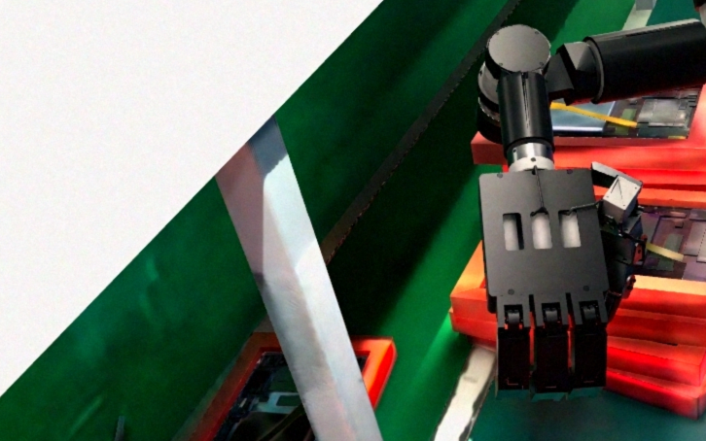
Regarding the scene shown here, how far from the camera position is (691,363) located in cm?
101.5

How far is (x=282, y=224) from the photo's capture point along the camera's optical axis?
0.707m

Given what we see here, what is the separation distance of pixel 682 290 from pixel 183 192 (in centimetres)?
66.7

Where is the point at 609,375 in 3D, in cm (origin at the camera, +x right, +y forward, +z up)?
(31.3, 108.7, -18.9)

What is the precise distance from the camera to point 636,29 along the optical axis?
38.87 inches

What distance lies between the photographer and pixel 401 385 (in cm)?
120.5

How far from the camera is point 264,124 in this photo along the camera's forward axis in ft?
2.233

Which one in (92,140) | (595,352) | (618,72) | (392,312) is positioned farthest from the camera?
(392,312)

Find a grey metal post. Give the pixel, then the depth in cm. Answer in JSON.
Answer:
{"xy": [300, 269], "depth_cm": 73.4}

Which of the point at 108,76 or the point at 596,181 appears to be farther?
the point at 596,181

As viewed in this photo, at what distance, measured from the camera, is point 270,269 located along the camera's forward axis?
736 mm

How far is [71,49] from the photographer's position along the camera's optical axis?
0.479 m

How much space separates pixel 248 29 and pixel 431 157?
1.137 m

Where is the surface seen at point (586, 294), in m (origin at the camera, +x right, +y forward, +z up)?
(0.206, 0.783, -0.065)

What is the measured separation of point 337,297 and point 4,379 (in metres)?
0.973

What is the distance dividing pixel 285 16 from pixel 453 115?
1243 mm

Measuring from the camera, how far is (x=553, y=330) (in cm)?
78.1

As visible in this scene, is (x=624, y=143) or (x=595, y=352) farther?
(x=624, y=143)
